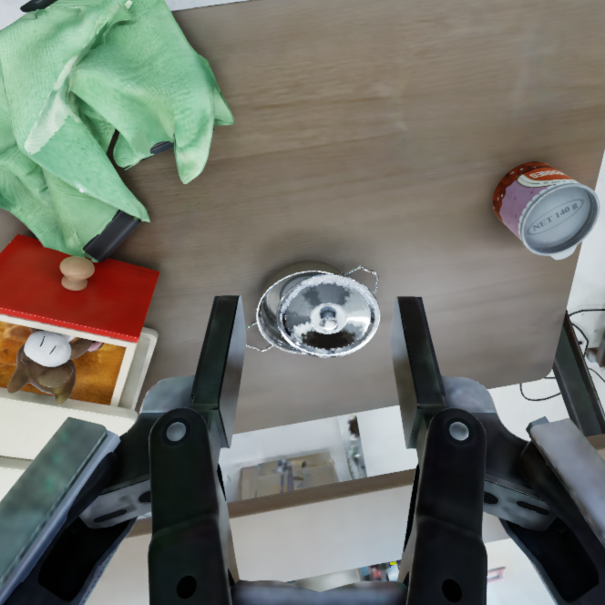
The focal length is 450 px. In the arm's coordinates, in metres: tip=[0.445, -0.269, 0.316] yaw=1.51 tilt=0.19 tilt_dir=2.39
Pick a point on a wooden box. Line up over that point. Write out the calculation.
Wooden box: pixel (41, 291)
Where the gripper would land: (278, 111)
Error right in the picture ≈ -0.181 m
Error up in the picture ≈ -0.104 m
Picture right, in the arm's axes = (cos(yaw), sin(yaw)) = (cos(1.51), sin(1.51)) = (0.061, 0.998)
Picture up, in the arm's axes = (-sin(yaw), cos(yaw)) = (-0.998, 0.061)
Move = error right × picture right + error up × picture up = -0.181 × (0.061, 0.998) + (-0.104) × (-0.998, 0.061) = (0.093, -0.187) m
Target = tip + move = (0.445, -0.269) + (0.093, -0.187) = (0.538, -0.456) m
Length of the move = √(0.093² + (-0.187)²) = 0.209 m
Already lined up (within 0.02 m)? 0.209 ≥ 0.02, so no
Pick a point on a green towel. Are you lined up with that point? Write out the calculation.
Green towel: pixel (32, 119)
Where the gripper would land: (278, 111)
Error right in the picture ≈ -0.155 m
Error up in the picture ≈ 0.014 m
Picture right, in the arm's axes = (cos(yaw), sin(yaw)) = (cos(1.51), sin(1.51)) = (0.061, 0.998)
Picture up, in the arm's axes = (-sin(yaw), cos(yaw)) = (-0.998, 0.061)
Move = error right × picture right + error up × picture up = -0.155 × (0.061, 0.998) + 0.014 × (-0.998, 0.061) = (-0.023, -0.154) m
Target = tip + move = (0.445, -0.269) + (-0.023, -0.154) = (0.422, -0.423) m
Length of the move = √((-0.023)² + (-0.154)²) = 0.156 m
Lined up (within 0.02 m)? 0.156 ≥ 0.02, so no
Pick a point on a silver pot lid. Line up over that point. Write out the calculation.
Silver pot lid: pixel (311, 306)
Where the gripper would land: (278, 111)
Error right in the picture ≈ 0.020 m
Error up in the picture ≈ -0.171 m
Picture right, in the arm's axes = (cos(yaw), sin(yaw)) = (cos(1.51), sin(1.51)) = (0.061, 0.998)
Picture up, in the arm's axes = (-sin(yaw), cos(yaw)) = (-0.998, 0.061)
Move = error right × picture right + error up × picture up = 0.020 × (0.061, 0.998) + (-0.171) × (-0.998, 0.061) = (0.172, 0.010) m
Target = tip + move = (0.445, -0.269) + (0.172, 0.010) = (0.617, -0.259) m
Length of the move = √(0.172² + 0.010²) = 0.172 m
Already lined up (within 0.02 m)? 0.172 ≥ 0.02, so no
